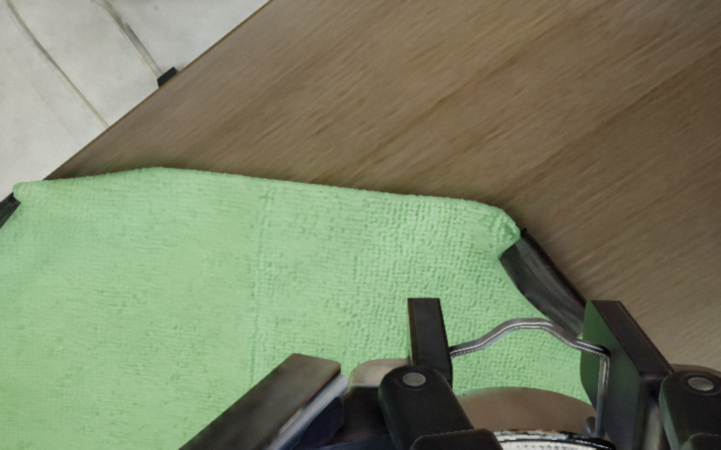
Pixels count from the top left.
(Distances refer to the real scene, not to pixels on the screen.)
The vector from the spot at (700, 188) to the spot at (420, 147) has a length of 4.3 inches.
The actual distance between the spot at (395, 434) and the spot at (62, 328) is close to 8.7 inches.
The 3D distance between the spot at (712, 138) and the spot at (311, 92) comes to 5.9 inches.
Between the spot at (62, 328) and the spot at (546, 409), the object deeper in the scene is the spot at (62, 328).
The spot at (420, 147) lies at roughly 10.6 inches from the camera.
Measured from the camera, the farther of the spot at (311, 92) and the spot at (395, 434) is the spot at (311, 92).
